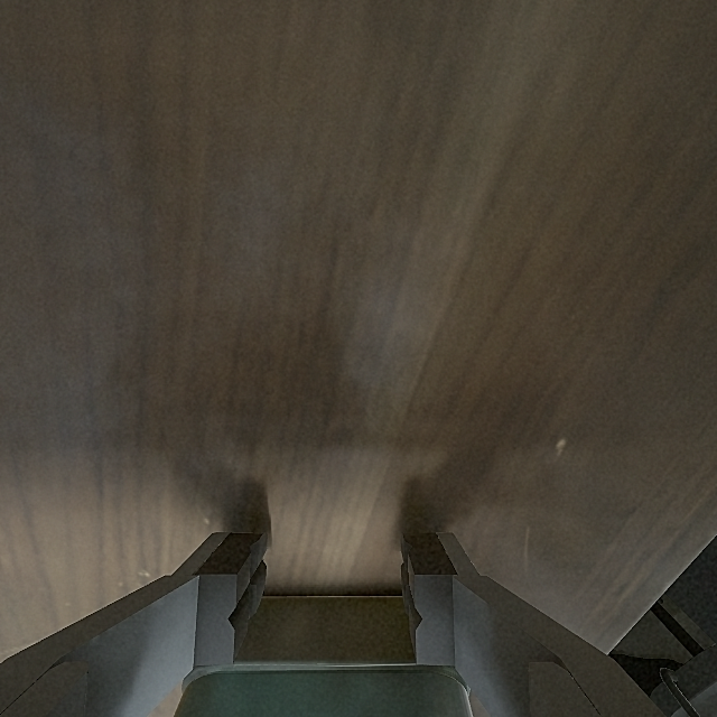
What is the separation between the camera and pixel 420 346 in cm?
5.6

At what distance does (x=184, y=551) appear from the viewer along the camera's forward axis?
7.5 centimetres

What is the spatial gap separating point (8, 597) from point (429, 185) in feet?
0.601

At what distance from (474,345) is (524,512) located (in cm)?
5.7

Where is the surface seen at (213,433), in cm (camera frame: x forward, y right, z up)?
(6.3, -3.9, -2.0)

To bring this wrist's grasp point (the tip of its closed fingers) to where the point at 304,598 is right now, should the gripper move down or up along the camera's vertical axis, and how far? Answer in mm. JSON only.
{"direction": "down", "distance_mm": 22}

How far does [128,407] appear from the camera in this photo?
0.061m

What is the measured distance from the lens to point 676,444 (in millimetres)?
64

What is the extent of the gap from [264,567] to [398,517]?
0.041 m

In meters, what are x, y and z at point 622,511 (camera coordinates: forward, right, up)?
(0.071, 0.080, -0.046)

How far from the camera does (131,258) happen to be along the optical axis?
51 mm

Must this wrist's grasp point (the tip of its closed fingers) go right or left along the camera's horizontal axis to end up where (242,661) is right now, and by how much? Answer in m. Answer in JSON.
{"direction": "left", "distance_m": 0.024}

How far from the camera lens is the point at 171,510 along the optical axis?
7.0 cm

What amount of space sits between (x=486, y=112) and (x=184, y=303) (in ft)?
0.239

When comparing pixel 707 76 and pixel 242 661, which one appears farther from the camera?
pixel 242 661

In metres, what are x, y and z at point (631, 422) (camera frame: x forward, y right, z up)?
(0.062, 0.073, -0.017)

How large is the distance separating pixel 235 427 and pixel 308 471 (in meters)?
0.023

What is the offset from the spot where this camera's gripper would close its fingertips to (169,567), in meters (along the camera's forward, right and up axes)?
(0.008, -0.055, -0.011)

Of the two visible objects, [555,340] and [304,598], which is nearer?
[555,340]

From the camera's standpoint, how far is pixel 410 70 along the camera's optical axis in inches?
1.66

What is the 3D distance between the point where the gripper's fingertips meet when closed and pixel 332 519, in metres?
0.009

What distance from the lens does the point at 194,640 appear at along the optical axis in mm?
49

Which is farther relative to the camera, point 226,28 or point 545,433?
point 545,433

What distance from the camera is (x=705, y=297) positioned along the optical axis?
0.175 feet

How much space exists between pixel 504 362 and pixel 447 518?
0.051 meters
